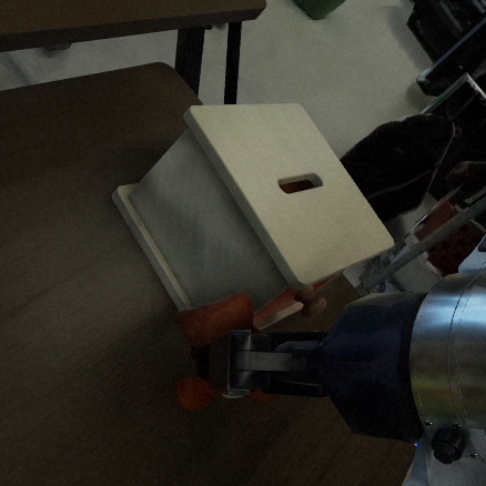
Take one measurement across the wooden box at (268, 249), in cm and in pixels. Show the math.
Physical size: about 17.1 cm
Edges: (186, 129), (314, 316)
Apparent size = sqrt((314 - 186)^2 + (316 - 129)^2) = 227 px
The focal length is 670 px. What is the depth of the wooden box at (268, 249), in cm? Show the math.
Depth = focal length * physical size / apparent size = 670 * 17.1 / 227 = 50.5 cm
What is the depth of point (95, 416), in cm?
41.0
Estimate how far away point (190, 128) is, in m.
0.469
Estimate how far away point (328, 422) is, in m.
0.544
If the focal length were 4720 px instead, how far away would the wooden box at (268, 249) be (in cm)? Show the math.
Depth = focal length * physical size / apparent size = 4720 * 17.1 / 227 = 355.6 cm
